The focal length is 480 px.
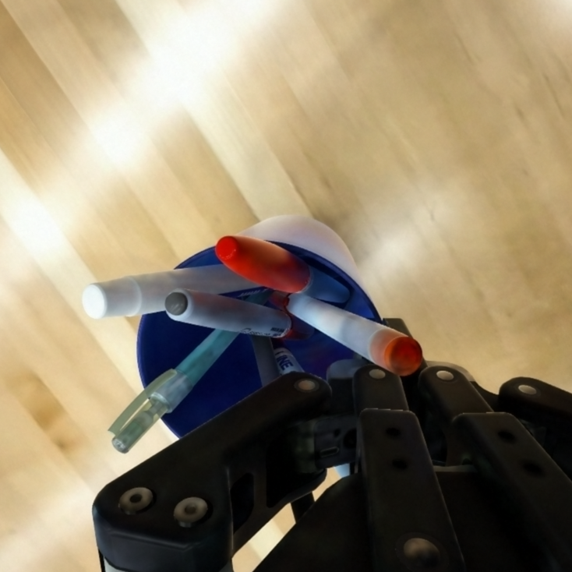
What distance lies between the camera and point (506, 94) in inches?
9.20

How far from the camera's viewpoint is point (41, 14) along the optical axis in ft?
0.83

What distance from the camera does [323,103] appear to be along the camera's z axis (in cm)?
24.6

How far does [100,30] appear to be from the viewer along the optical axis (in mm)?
251

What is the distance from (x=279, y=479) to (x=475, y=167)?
19.4 centimetres

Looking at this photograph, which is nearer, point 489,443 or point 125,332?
point 489,443

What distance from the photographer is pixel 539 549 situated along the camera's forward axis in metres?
0.07

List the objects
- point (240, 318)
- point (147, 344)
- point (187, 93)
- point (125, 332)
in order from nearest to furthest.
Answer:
point (240, 318)
point (147, 344)
point (187, 93)
point (125, 332)

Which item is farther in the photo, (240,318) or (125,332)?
(125,332)

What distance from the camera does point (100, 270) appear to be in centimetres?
28.9

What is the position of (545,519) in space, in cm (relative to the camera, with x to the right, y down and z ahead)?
(3.9, 3.5, 7.1)

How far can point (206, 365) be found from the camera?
0.539ft

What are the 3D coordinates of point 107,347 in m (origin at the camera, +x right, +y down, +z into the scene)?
(-0.113, 0.039, 0.304)

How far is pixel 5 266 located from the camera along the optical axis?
0.30m

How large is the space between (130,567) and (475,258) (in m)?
0.23

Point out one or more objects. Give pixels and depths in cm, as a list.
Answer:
- marker (254,315): 15.1 cm
- translucent writing utensil (164,388): 15.3 cm
- white pen (358,333): 10.7 cm

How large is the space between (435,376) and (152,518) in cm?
7.4

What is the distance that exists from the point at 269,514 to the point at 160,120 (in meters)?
0.22
